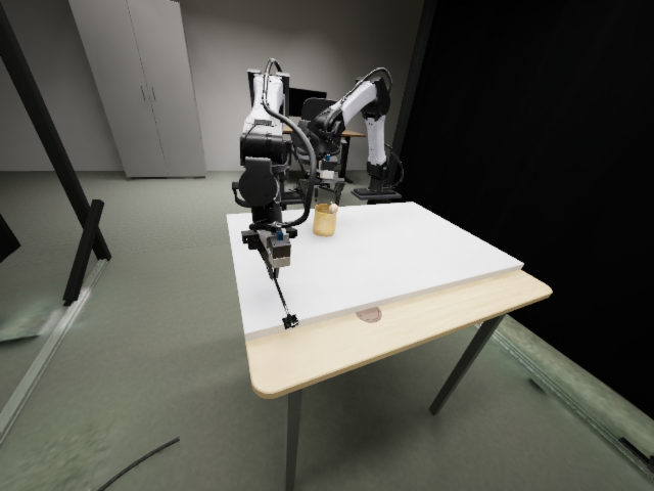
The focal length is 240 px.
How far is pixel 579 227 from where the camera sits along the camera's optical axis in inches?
48.24

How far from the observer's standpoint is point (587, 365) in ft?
4.195

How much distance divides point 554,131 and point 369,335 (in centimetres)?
162.4

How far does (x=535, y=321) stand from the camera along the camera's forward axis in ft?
4.792

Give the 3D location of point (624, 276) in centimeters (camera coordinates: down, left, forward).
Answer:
(14.4, -137.6, 110.5)

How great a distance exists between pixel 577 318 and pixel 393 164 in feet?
5.087

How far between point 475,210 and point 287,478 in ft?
6.281

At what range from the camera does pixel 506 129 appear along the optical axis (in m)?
1.576

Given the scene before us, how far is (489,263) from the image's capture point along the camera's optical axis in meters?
0.698

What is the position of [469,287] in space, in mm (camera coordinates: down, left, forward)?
(110, -371, 622)

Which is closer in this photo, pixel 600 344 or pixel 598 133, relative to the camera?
pixel 598 133

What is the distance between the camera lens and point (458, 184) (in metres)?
1.953

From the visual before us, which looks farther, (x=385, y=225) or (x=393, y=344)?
(x=385, y=225)

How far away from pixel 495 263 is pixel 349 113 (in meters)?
0.624

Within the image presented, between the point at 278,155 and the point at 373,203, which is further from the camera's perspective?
the point at 373,203

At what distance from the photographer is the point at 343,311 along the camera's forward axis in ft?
1.606

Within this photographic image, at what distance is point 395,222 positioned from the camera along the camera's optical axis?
2.897ft
